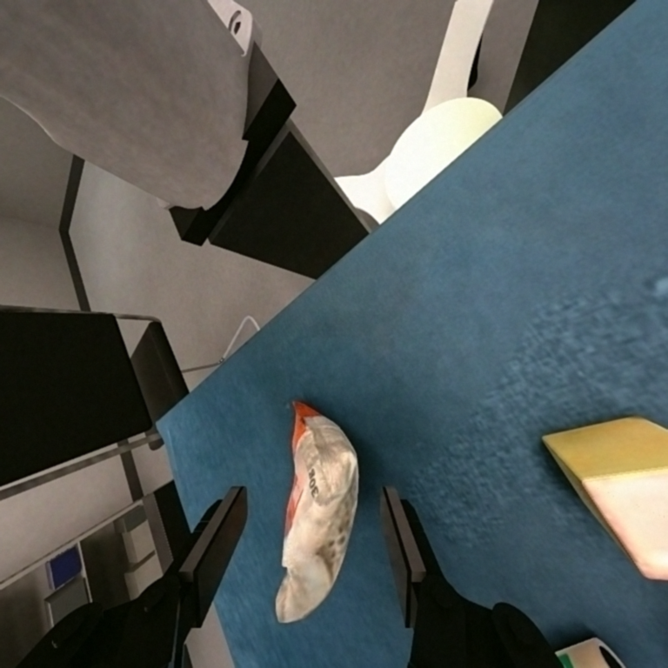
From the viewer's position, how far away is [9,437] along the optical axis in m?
0.436

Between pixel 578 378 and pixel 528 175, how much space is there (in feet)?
0.344

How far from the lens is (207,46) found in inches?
5.31

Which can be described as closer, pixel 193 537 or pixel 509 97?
pixel 193 537

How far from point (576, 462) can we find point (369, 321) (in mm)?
115

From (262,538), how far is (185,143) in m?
0.375

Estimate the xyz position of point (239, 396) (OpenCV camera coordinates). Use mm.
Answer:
(-104, 69, 217)

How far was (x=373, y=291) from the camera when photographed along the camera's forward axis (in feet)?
0.460

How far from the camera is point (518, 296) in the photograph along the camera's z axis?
0.342 feet

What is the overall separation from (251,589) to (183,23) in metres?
0.503

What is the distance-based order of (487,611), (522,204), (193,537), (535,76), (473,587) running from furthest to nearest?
(535,76)
(473,587)
(522,204)
(193,537)
(487,611)

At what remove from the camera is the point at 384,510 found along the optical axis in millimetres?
98

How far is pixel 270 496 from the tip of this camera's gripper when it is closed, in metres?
0.137

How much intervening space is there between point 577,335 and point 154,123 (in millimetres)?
286

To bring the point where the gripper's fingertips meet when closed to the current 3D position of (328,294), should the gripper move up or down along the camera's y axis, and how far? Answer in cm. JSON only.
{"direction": "up", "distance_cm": 12.2}

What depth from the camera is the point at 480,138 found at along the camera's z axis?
0.108 meters

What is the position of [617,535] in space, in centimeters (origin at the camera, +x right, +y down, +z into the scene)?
(10.3, 7.3, 7.1)

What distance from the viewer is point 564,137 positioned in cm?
9.3

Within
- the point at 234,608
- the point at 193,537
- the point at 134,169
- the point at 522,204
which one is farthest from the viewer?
the point at 234,608

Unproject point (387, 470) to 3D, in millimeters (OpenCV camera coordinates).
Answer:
(39, 100, 143)

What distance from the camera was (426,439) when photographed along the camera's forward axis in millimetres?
130

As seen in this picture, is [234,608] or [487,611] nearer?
[487,611]

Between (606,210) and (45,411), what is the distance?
38.08 inches

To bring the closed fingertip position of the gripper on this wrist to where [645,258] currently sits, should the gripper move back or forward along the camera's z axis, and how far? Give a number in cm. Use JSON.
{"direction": "back", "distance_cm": 2.2}

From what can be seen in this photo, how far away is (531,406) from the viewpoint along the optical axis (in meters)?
0.104

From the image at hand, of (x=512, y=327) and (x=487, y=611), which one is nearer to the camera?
(x=487, y=611)

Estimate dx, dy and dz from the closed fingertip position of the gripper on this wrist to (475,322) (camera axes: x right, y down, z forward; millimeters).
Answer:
(93, -97, 7)
